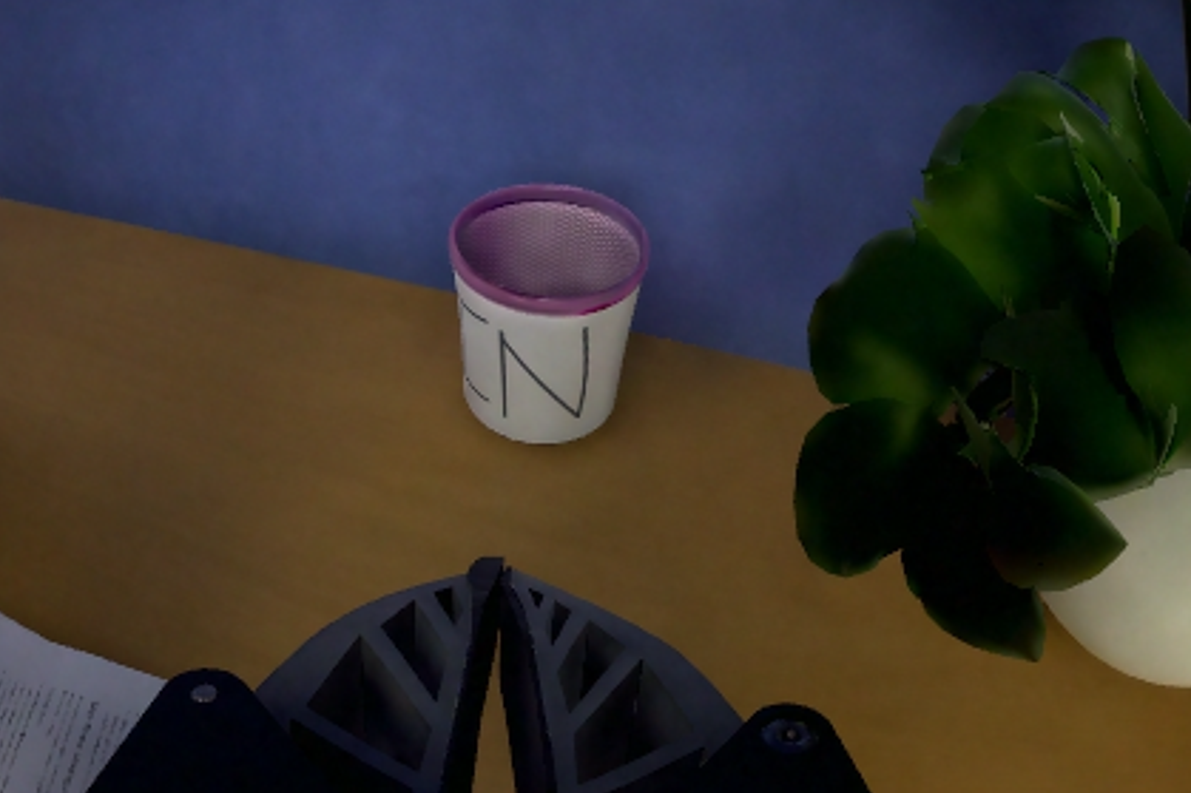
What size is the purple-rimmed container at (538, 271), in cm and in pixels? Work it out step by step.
Actual span ≈ 12.5 cm
Opposite edges: (550, 184), (550, 443)
Apparent span = 443 − 184 = 259 px
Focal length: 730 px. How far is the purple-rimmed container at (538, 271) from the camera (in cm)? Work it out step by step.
Depth = focal length × actual span / apparent span = 730 × 12.5 / 259 = 35.2 cm
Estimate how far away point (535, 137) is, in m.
0.359
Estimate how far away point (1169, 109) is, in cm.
9.7
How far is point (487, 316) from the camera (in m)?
0.304
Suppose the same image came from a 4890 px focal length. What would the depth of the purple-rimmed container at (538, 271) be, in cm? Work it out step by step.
Depth = focal length × actual span / apparent span = 4890 × 12.5 / 259 = 236.0 cm
